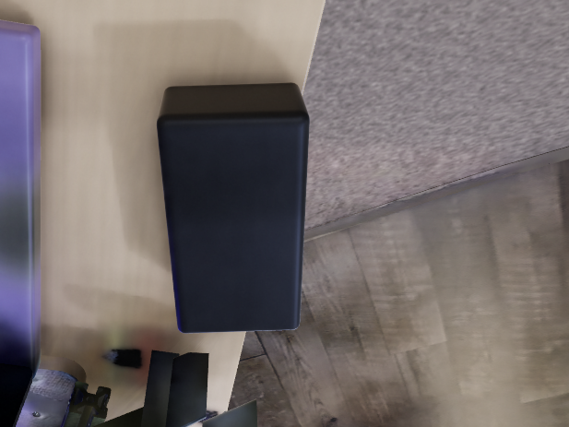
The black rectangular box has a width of 7.4 cm.
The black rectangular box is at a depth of 29.4 cm.
